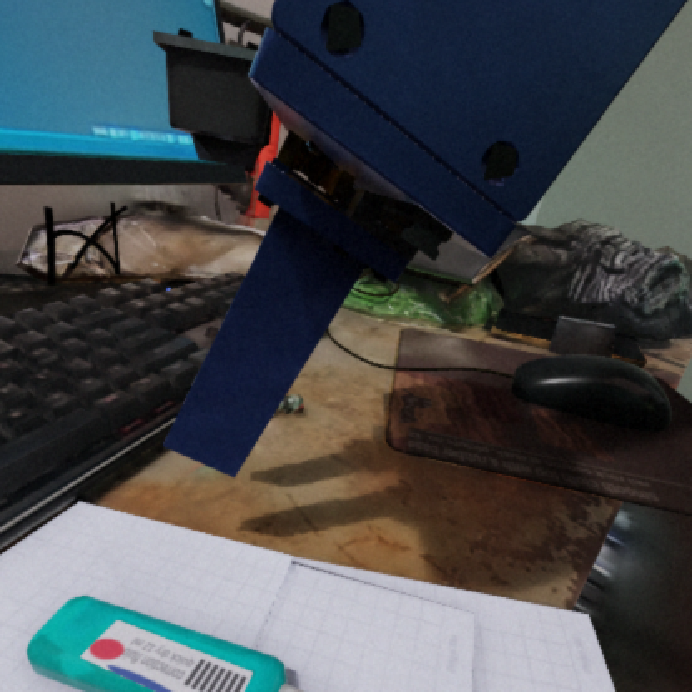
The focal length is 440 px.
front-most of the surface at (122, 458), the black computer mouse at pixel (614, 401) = the surface at (122, 458)
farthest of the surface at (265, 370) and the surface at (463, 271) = the surface at (463, 271)
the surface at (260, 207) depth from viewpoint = 0.769 meters
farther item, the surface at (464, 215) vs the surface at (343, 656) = the surface at (343, 656)
